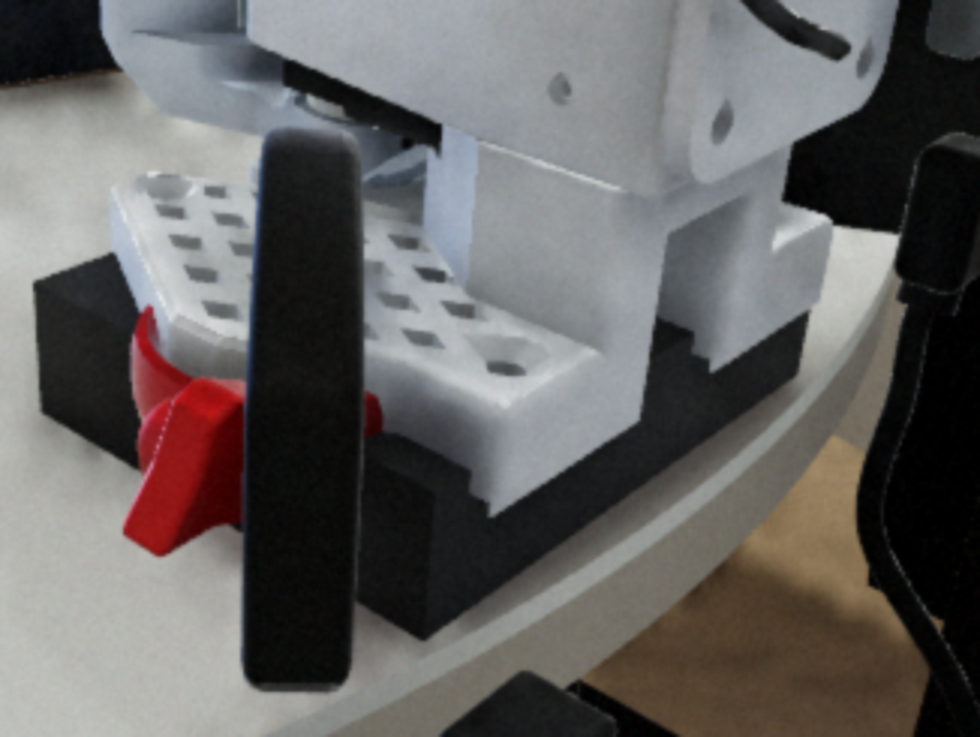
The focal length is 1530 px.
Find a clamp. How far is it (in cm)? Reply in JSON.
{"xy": [314, 296], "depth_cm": 14.5}
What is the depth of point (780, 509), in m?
1.541
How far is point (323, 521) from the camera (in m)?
0.142
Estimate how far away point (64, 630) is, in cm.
19.3
